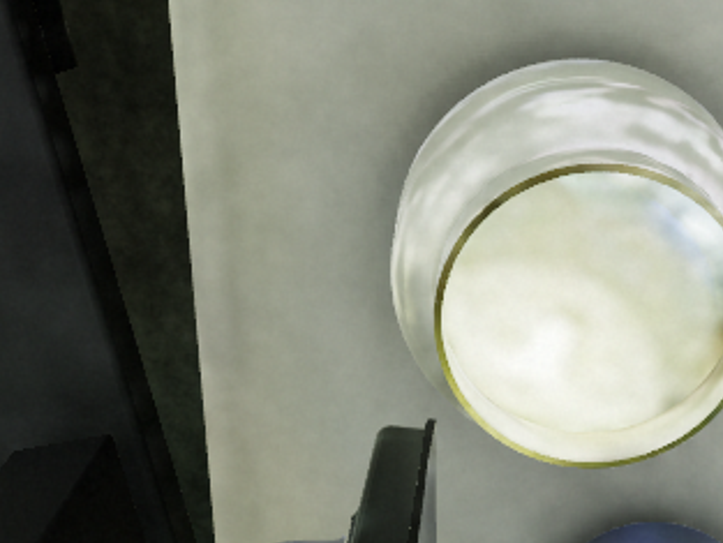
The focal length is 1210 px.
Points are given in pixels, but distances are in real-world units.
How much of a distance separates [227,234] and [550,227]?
0.287 feet

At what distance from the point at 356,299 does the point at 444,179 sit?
0.063 meters

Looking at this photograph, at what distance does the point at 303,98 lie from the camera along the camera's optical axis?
274mm

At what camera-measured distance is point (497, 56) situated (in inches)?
10.50

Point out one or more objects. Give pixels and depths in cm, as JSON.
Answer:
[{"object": "candle jar", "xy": [516, 299], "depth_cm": 23.5}]

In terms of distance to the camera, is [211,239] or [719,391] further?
[211,239]

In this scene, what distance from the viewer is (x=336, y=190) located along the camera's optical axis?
0.918 feet

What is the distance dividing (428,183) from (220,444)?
10.2 cm

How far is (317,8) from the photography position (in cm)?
26.7

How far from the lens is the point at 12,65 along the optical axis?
0.633 m

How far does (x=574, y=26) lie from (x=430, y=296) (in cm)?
7.2

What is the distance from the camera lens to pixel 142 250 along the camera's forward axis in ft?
2.511

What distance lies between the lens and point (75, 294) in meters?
0.670

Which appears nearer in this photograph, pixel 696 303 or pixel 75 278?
pixel 696 303

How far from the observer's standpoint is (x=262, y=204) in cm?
28.3

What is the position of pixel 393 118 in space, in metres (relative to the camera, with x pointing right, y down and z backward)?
(0.007, -0.034, -0.273)

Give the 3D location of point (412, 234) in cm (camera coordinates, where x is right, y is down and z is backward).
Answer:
(1.0, -0.7, -23.7)

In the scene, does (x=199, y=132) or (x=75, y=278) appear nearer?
(x=199, y=132)
